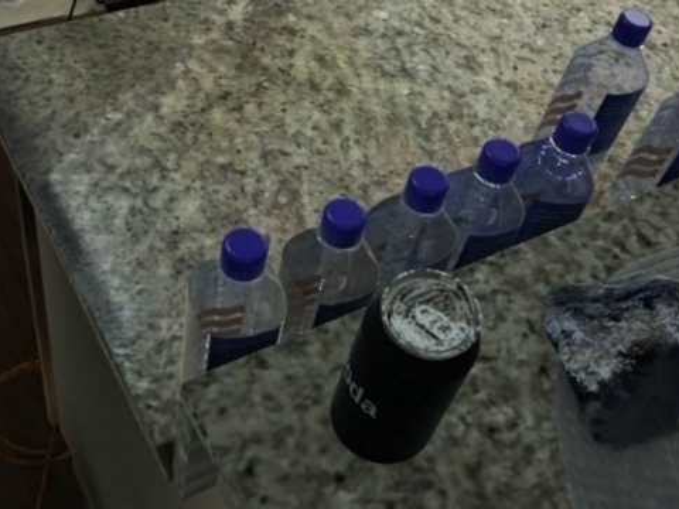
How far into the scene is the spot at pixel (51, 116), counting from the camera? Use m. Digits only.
0.85
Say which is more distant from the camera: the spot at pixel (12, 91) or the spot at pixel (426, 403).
spot at pixel (12, 91)
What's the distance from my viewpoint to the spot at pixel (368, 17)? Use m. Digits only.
1.03
